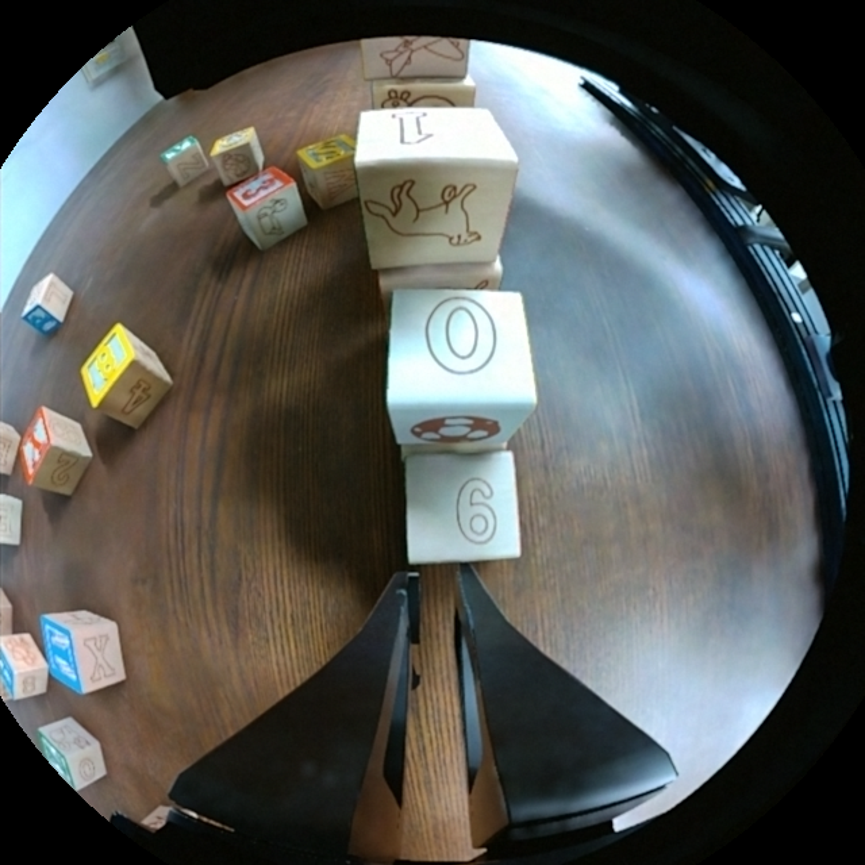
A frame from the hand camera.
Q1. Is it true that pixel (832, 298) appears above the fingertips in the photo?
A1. Yes.

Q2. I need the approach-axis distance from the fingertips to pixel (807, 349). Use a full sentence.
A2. Along the gripper's pointing direction, pixel (807, 349) lies ahead of the fingertips by 0.058 meters.

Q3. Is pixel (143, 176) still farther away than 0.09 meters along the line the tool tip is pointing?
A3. Yes

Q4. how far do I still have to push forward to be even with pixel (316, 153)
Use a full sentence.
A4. Along the gripper's pointing direction, pixel (316, 153) lies ahead of the fingertips by 0.110 meters.

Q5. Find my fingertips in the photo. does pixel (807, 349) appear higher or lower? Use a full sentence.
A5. Pixel (807, 349) is higher in the photo.

